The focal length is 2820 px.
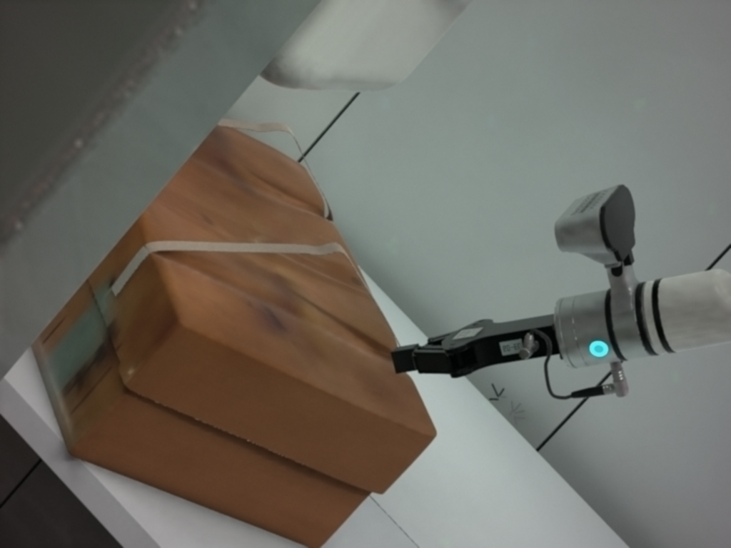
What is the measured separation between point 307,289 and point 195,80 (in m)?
0.666

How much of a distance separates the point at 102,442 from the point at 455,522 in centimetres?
51.5

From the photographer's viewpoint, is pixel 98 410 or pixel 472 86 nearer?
pixel 98 410

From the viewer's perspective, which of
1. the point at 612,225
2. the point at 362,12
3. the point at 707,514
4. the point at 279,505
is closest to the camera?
the point at 362,12

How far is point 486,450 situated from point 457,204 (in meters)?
0.271

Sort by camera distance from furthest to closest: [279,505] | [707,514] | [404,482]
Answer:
[707,514] → [404,482] → [279,505]

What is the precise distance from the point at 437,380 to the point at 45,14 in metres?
1.238

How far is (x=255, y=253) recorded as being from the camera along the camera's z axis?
92.47 inches

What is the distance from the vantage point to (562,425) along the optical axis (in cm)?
288.6

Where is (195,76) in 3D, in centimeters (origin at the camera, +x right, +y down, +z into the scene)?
(-10.3, -12.0, 170.5)

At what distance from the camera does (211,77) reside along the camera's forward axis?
1.724 m

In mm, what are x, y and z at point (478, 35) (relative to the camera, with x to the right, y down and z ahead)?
(116, -244, 2882)

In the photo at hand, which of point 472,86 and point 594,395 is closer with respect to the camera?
point 594,395

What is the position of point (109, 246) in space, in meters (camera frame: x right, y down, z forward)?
(-0.165, -0.018, 1.818)

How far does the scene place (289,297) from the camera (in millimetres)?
2312

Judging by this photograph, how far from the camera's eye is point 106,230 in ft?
5.882

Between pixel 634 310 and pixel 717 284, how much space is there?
0.066m

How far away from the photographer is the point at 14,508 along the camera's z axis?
313.6cm

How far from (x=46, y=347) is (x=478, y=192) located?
746 mm

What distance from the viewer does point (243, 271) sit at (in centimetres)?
229.2

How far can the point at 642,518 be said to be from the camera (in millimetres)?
2855

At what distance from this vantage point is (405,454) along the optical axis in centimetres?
230.4

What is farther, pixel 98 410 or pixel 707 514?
pixel 707 514
